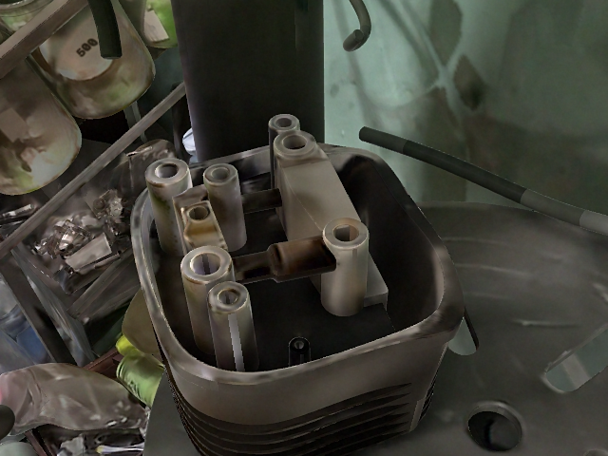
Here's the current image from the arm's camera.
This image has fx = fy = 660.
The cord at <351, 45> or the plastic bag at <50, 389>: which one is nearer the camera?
cord
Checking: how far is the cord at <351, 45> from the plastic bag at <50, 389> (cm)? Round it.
52
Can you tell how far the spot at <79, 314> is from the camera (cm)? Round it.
85
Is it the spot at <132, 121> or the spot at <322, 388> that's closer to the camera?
spot at <322, 388>
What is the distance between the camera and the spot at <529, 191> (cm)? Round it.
34
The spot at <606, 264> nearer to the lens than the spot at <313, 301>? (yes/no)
no
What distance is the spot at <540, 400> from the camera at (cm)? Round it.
27
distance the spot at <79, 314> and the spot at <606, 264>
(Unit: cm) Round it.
69
